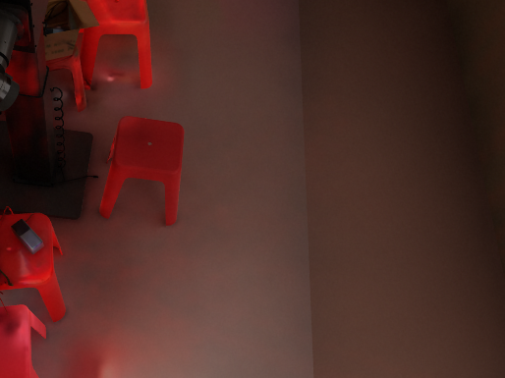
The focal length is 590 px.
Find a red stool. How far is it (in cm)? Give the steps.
Position in the image: (134, 132)
Edge pixels: (110, 166), (180, 174)
Size in pixels = sqrt((180 - 110)^2 + (174 - 166)^2) = 70 px
Actual size ≈ 30.6 cm
Depth = focal length * actual size / size in pixels = 590 * 30.6 / 70 = 257.9 cm
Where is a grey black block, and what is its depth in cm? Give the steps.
Position in the image: (33, 241)
Edge pixels: (14, 222), (39, 249)
Size in pixels = sqrt((39 - 14)^2 + (249 - 222)^2) = 37 px
Actual size ≈ 13.8 cm
Depth = focal length * actual size / size in pixels = 590 * 13.8 / 37 = 220.1 cm
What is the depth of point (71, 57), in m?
2.77
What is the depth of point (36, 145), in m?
2.55
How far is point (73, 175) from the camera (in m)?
2.90
